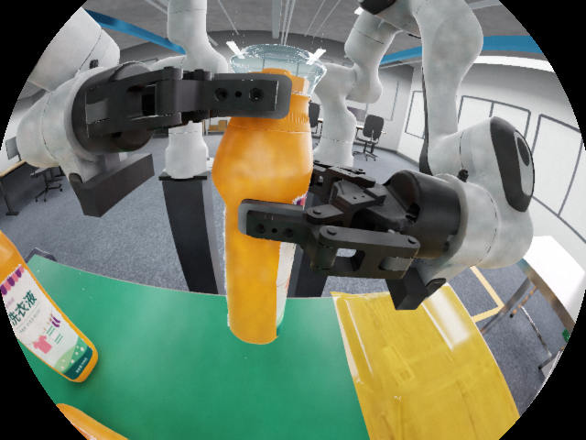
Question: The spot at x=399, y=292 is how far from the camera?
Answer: 16.5 cm

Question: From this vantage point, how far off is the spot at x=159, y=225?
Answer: 159.1 cm

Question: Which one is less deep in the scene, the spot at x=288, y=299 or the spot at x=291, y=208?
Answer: the spot at x=291, y=208

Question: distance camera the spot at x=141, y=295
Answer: 29.9 cm

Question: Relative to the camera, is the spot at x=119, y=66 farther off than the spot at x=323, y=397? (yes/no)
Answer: no

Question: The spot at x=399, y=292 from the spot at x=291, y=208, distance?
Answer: 13.2 cm

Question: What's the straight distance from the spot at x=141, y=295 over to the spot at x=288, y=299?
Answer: 28.3 cm

